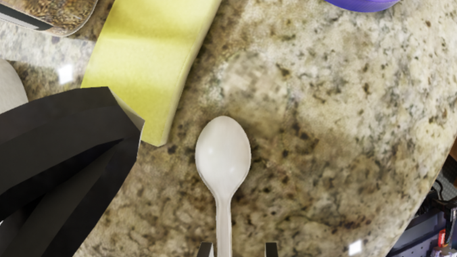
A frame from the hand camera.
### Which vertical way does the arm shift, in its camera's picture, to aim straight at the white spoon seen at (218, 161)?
Up

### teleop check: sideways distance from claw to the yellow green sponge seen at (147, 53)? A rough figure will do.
6 cm to the left

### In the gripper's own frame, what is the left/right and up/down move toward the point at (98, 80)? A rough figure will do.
9 cm to the left, 11 cm up

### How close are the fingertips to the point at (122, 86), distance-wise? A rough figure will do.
Approximately 13 cm

